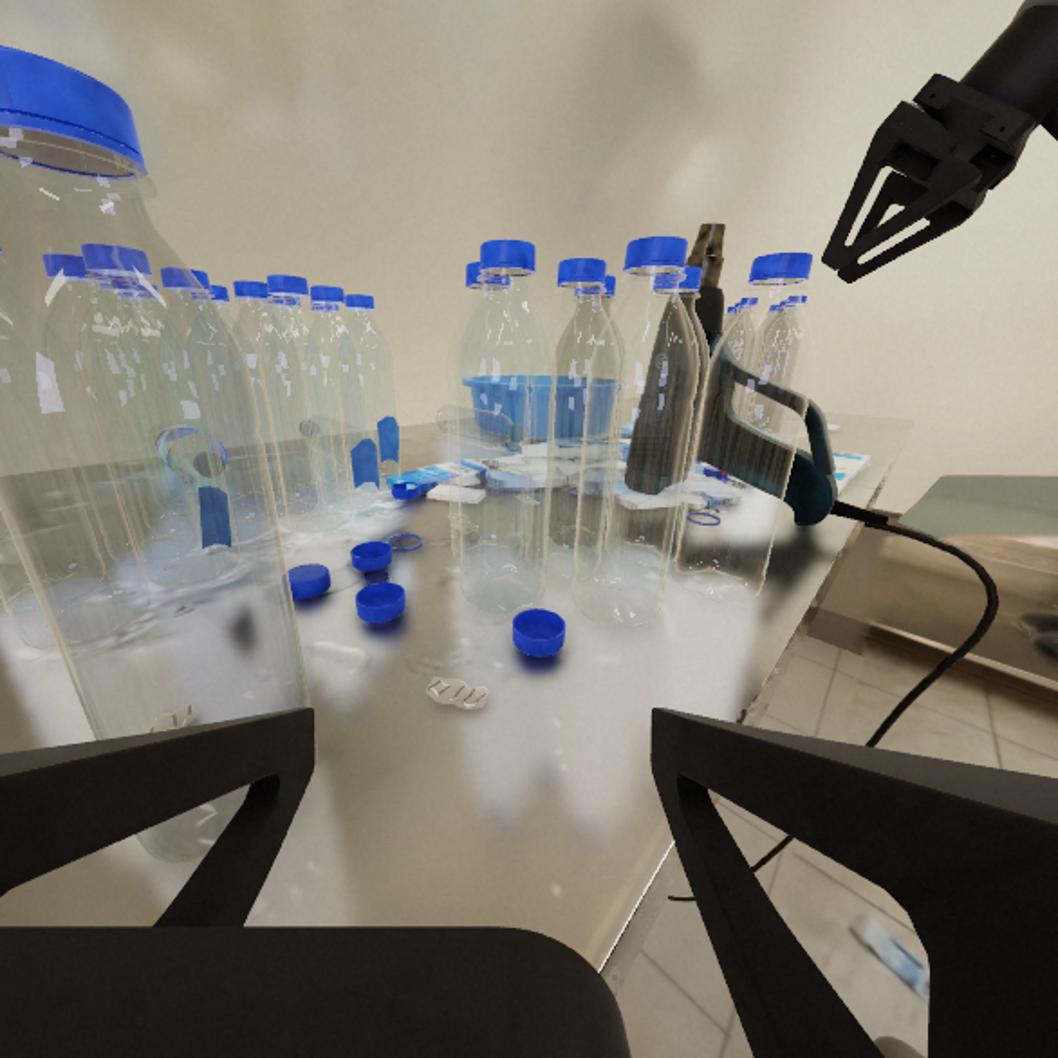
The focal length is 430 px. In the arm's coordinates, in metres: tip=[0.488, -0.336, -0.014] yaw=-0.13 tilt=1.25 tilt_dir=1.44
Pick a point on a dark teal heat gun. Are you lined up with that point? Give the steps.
Dark teal heat gun: pixel (813, 468)
Where the gripper would land if it went straight down: (483, 931)
Gap right in the image ≈ 0.278 m
Gap up in the image ≈ 0.297 m
Image right, in the arm's axes = (cos(yaw), sin(yaw)) = (cos(-0.13), sin(-0.13)) = (0.992, -0.130)
Image up, in the arm's axes = (-sin(yaw), cos(yaw)) = (0.130, 0.992)
Move = gap right * image right + gap up * image up = 0.278 * (0.992, -0.130) + 0.297 * (0.130, 0.992) = (0.314, 0.258) m
Target = tip + move = (0.488, -0.336) + (0.314, 0.258) = (0.802, -0.078) m
Length of the move = sqrt(0.314^2 + 0.258^2) = 0.406 m
Lined up (within 0.02 m)? 0.406 >= 0.02, so no
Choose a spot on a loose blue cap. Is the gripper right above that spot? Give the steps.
Loose blue cap: pixel (547, 631)
Where the gripper would land if it went straight down: (483, 931)
Gap right in the image ≈ 0.030 m
Gap up in the image ≈ 0.134 m
Image right, in the arm's axes = (cos(yaw), sin(yaw)) = (cos(-0.13), sin(-0.13)) = (0.992, -0.130)
Image up, in the arm's axes = (-sin(yaw), cos(yaw)) = (0.130, 0.992)
Move = gap right * image right + gap up * image up = 0.030 * (0.992, -0.130) + 0.134 * (0.130, 0.992) = (0.047, 0.129) m
Target = tip + move = (0.488, -0.336) + (0.047, 0.129) = (0.535, -0.207) m
Length of the move = sqrt(0.047^2 + 0.129^2) = 0.137 m
Lined up (within 0.02 m)? 0.137 >= 0.02, so no
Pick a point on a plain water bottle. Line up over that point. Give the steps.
Plain water bottle: pixel (313, 428)
Where the gripper would land if it went straight down: (483, 931)
Gap right in the image ≈ -0.150 m
Gap up in the image ≈ 0.270 m
Image right, in the arm's axes = (cos(yaw), sin(yaw)) = (cos(-0.13), sin(-0.13)) = (0.992, -0.130)
Image up, in the arm's axes = (-sin(yaw), cos(yaw)) = (0.130, 0.992)
Move = gap right * image right + gap up * image up = -0.150 * (0.992, -0.130) + 0.270 * (0.130, 0.992) = (-0.114, 0.287) m
Target = tip + move = (0.488, -0.336) + (-0.114, 0.287) = (0.374, -0.049) m
Length of the move = sqrt((-0.114)^2 + 0.287^2) = 0.309 m
Lined up already (within 0.02 m)? 0.309 >= 0.02, so no
